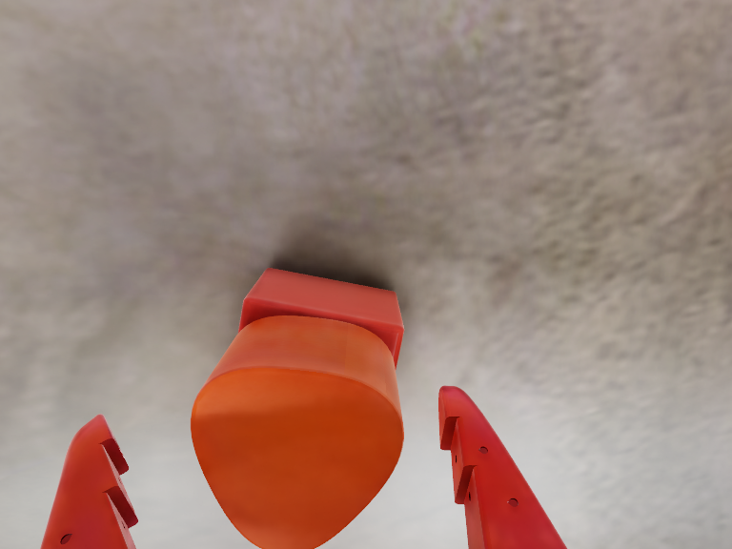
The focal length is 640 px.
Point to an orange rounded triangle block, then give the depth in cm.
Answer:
[263,409], 11.1 cm

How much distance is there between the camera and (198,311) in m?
0.184

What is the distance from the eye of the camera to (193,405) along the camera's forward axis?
0.366ft

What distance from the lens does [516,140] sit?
0.176 metres

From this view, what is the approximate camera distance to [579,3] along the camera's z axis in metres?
0.169

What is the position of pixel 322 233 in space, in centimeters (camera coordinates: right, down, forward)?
(-1.2, -1.2, 18.0)

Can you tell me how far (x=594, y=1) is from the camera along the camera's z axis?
0.169 metres

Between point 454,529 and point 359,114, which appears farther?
point 454,529

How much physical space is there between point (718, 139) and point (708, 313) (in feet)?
0.162

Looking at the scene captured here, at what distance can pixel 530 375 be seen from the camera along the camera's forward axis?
18.9 centimetres

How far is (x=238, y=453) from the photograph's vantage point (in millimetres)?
113

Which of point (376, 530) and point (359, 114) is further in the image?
point (376, 530)

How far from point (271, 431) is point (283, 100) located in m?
0.097

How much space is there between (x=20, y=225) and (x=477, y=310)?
13.2 cm

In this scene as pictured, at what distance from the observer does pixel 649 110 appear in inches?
6.86

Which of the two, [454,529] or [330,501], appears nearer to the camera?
[330,501]

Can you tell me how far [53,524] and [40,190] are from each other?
10.9 cm

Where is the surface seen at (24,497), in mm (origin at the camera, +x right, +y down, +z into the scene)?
(-104, 68, 195)
